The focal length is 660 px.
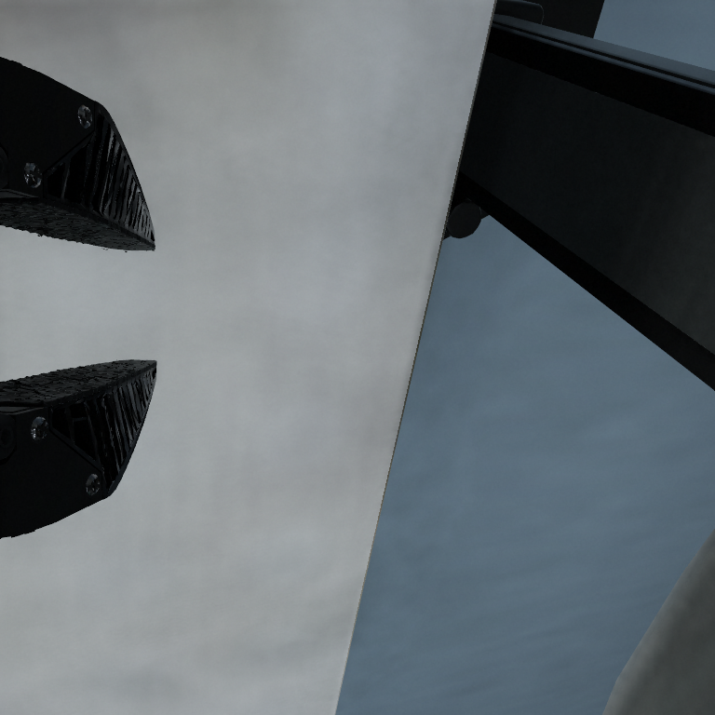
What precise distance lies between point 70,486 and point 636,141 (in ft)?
1.298

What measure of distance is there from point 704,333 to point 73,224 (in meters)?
0.343

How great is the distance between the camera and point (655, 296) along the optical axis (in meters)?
0.404

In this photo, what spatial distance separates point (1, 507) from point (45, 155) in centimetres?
6.7

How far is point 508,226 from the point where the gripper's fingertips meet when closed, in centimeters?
41.4

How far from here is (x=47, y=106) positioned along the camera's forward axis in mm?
128

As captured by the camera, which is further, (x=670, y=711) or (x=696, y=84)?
(x=696, y=84)

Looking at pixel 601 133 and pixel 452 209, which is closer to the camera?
pixel 601 133

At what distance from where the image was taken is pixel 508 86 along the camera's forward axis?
1.766 ft

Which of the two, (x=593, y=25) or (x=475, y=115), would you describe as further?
(x=593, y=25)

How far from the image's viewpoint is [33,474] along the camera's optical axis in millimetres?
126

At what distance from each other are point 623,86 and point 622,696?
398 millimetres

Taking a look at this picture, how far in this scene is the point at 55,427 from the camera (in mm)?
138

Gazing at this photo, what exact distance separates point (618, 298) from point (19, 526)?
400 mm

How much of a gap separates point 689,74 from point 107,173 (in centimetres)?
38.1

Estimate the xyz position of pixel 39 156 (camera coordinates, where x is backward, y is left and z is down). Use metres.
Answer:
(-0.126, 0.061, -0.038)

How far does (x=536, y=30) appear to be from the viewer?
547 millimetres

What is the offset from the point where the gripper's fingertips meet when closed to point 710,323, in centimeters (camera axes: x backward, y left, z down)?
(-16.9, -26.2, -0.3)

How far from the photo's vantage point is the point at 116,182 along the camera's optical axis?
0.516ft

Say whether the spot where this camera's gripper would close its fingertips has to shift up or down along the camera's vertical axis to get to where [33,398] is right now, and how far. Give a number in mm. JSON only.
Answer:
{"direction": "down", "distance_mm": 24}

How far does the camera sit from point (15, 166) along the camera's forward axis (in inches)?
4.69

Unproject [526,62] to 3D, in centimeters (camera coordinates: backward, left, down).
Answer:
(-51.8, -13.3, -23.2)

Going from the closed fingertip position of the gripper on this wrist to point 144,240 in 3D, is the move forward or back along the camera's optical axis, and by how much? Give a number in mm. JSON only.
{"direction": "back", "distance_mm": 19}

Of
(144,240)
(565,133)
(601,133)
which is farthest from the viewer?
(565,133)

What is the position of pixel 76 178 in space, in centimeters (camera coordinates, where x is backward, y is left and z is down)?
(-14.2, 6.0, -3.9)

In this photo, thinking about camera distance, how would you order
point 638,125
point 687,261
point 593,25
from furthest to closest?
point 593,25
point 638,125
point 687,261

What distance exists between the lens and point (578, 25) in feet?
2.700
